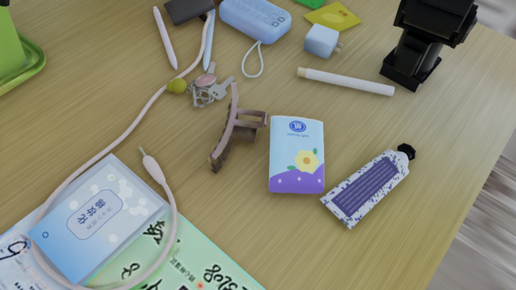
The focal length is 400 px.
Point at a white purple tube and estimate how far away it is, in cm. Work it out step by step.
Location: (359, 186)
Edges: (357, 171), (382, 197)
Apparent span = sqrt((382 - 357)^2 + (197 - 171)^2) = 36 px
Real span: about 4.3 cm
Distance = focal length * real span / apparent span = 400 * 4.3 / 36 = 47.8 cm
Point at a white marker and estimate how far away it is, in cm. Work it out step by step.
Location: (364, 86)
Edges: (297, 71), (393, 91)
Apparent span = sqrt((393 - 297)^2 + (91 - 71)^2) = 98 px
Real span: about 13.8 cm
Distance = focal length * real span / apparent span = 400 * 13.8 / 98 = 56.3 cm
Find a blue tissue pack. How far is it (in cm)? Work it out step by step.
Location: (304, 139)
Edges: (269, 154), (323, 155)
Apparent span = sqrt((323 - 269)^2 + (155 - 154)^2) = 54 px
Real span: about 6.4 cm
Distance = focal length * real span / apparent span = 400 * 6.4 / 54 = 47.4 cm
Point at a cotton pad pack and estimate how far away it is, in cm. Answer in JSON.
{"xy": [81, 226], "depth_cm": 42.2}
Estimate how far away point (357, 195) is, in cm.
46.2
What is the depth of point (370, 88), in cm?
56.8
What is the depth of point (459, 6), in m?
0.452
